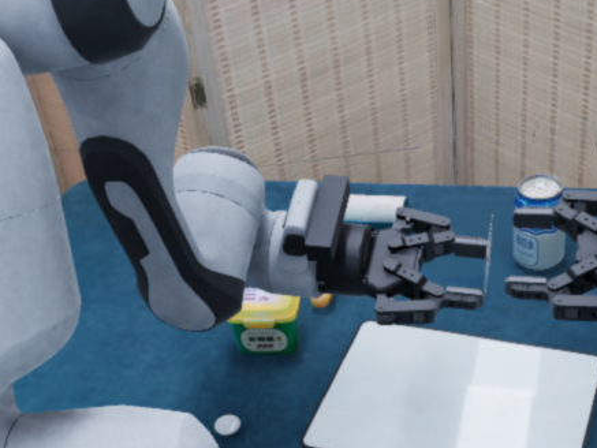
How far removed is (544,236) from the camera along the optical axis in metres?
1.280

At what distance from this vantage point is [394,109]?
71.93 inches

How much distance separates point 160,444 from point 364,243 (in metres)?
0.453

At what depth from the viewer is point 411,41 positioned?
178.5 centimetres

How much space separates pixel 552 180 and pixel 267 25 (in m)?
0.550

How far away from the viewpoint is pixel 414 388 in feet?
3.816

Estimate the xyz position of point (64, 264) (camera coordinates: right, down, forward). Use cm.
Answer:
(-13.9, 2.4, 61.1)

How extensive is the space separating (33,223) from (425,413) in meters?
0.653

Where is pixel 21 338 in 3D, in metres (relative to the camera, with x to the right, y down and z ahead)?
(-0.159, 0.066, 0.584)

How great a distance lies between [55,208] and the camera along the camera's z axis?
605 mm

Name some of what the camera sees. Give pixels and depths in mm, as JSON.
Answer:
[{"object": "white board", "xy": [507, 391], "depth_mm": 1140}]

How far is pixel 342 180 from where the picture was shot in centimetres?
102.7

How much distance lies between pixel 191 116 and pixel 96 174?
2.708ft

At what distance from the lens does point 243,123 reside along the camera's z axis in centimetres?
166.9

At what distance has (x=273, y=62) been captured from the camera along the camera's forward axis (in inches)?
64.97
